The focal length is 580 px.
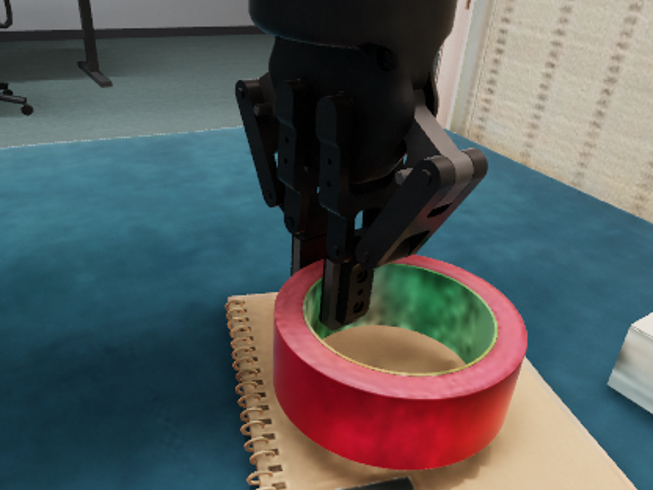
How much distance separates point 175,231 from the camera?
0.410 m

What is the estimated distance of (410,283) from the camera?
27.6cm

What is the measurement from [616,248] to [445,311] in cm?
22.4

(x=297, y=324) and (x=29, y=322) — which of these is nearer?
(x=297, y=324)

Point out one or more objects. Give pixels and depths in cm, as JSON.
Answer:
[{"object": "pink tape roll", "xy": [408, 413], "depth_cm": 19.6}]

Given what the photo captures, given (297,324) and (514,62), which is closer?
(297,324)

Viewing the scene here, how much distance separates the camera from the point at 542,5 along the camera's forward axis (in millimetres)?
573

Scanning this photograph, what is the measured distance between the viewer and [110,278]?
1.149 feet

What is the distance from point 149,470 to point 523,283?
0.256 m

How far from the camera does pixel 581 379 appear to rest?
0.292m

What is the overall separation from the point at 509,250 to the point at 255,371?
227mm

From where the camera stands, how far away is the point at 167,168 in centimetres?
51.4

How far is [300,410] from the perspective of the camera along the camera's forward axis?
218 mm

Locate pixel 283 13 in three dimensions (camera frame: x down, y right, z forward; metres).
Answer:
(-0.074, -0.014, 0.188)

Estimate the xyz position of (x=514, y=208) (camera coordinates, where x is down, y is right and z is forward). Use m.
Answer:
(-0.031, 0.157, 0.484)

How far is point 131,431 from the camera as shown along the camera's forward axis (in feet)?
0.802

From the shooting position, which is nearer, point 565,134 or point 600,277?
point 600,277

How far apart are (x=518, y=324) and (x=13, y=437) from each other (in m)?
0.215
